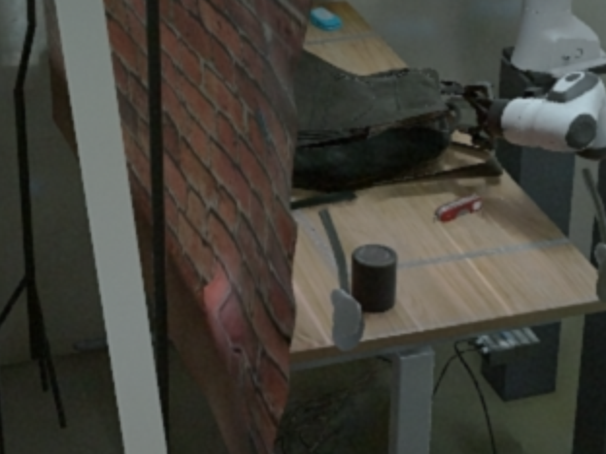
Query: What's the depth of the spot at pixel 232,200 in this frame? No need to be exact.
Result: About 3.5m
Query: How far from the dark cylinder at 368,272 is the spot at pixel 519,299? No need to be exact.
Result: About 0.3m
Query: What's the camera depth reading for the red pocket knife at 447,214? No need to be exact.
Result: About 3.9m
